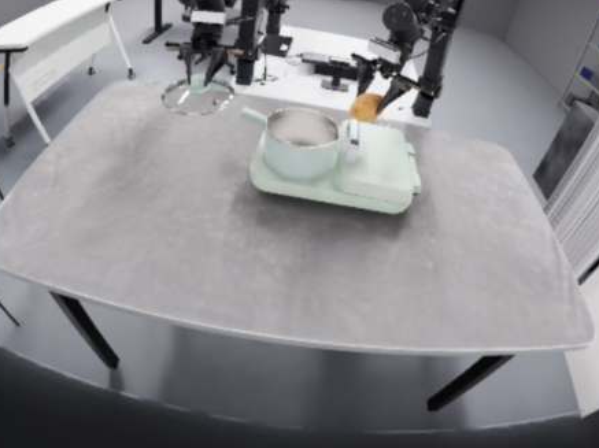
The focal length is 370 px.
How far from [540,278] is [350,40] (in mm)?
1332

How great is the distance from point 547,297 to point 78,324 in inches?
47.72

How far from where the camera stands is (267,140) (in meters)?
0.73

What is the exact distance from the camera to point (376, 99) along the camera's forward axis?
0.71 metres

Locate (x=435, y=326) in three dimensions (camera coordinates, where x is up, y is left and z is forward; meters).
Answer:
(-0.189, -0.241, 0.610)

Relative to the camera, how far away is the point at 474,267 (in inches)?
28.21

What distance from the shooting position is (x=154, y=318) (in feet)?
1.88

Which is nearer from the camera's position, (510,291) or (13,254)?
(13,254)

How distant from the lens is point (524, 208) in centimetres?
88.3

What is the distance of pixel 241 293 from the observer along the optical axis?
617mm

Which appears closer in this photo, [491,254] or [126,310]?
[126,310]

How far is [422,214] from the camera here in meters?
0.81

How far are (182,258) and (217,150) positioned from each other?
1.112ft

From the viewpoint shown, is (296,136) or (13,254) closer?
(13,254)

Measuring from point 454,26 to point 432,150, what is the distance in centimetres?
37.1

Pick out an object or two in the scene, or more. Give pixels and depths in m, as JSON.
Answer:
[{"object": "lid", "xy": [185, 100], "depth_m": 0.669}, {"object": "green breakfast machine", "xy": [369, 163], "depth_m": 0.768}, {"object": "orange brown potato", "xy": [359, 111], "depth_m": 0.695}, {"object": "green small steamer pot", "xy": [302, 150], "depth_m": 0.693}]

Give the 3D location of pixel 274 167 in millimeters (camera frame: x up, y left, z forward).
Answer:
(116, 52, 751)

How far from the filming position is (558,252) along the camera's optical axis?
77.7 centimetres
